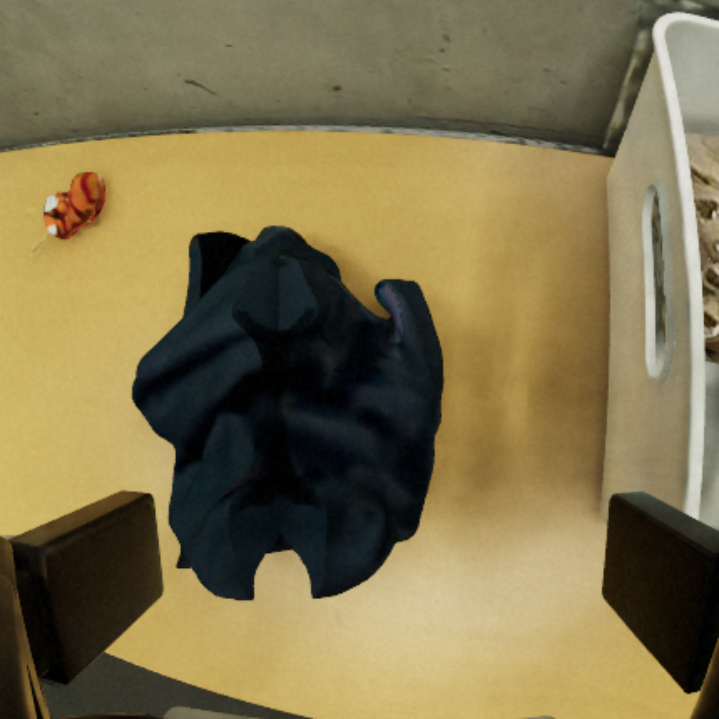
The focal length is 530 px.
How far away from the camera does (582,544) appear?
1.044 feet

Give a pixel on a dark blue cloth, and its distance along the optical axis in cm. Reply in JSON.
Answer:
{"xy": [261, 336], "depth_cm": 27.2}

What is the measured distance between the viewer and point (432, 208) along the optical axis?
38.3 cm

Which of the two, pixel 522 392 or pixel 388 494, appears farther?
pixel 522 392

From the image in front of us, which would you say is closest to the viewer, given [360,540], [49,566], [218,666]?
[49,566]

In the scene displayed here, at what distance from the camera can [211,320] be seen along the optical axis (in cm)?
26.1

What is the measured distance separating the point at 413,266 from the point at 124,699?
1.33 metres

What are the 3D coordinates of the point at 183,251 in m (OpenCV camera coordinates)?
(-0.144, -0.087, 0.411)

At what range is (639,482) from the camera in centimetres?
24.2

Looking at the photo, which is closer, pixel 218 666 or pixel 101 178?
pixel 218 666

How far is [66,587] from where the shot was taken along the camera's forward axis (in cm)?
6.3

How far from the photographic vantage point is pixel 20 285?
0.44 meters

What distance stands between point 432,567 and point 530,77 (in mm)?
341

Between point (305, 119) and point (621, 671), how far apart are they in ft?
1.62

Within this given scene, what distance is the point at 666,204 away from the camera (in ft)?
0.73

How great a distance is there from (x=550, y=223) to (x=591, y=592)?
265 mm

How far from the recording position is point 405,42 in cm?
30.8

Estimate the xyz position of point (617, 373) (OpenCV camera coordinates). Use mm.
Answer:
(163, 9, 309)
